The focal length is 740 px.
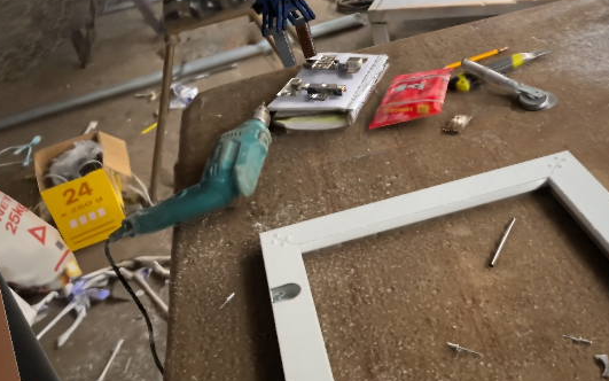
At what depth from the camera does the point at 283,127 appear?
1.192 m

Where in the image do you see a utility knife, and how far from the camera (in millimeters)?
(510, 59), 1207 millimeters

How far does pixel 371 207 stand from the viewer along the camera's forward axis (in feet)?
3.067

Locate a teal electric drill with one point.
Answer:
[239, 157]

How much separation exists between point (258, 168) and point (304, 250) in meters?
0.195

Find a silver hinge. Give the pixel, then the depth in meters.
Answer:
[354,64], 1.258 meters

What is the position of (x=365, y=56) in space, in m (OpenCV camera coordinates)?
(0.109, -0.239, 1.318)

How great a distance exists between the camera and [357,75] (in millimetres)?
1257

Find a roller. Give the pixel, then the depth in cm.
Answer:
[529, 102], 109.2 cm

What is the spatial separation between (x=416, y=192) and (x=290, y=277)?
0.206 meters

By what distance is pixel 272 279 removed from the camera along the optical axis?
0.856 meters

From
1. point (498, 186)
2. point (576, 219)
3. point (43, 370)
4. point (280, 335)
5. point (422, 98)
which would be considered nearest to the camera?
point (43, 370)

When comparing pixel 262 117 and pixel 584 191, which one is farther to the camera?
pixel 262 117

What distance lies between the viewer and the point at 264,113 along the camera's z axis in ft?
3.858

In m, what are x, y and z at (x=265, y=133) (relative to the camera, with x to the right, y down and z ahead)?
(-0.058, -0.085, 1.105)

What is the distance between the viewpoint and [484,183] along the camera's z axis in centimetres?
92.6

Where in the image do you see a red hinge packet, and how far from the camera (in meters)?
[424,88], 1.152 meters

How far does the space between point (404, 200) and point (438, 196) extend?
0.141 ft

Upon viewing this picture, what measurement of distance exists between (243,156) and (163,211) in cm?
13.5

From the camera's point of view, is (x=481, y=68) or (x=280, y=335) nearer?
(x=280, y=335)

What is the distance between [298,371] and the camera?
72.9 centimetres

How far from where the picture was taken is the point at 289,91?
48.01 inches
